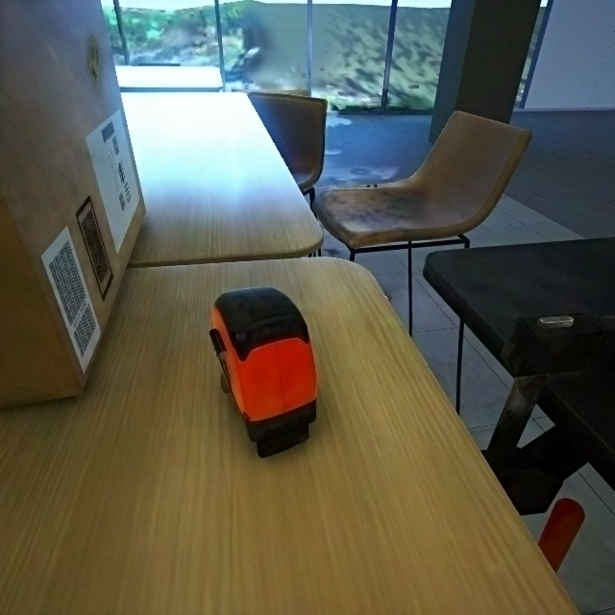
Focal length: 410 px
Is the seat seen at (462,201) or is point (282,356) the farther one from the camera?
1. the seat seen at (462,201)
2. point (282,356)
1
Is point (458,381) or is point (243,462) the farther one from the camera?
1. point (243,462)
2. point (458,381)
2
Is point (269,248) or is point (327,485) the farther one from the camera?
1. point (327,485)
2. point (269,248)
2
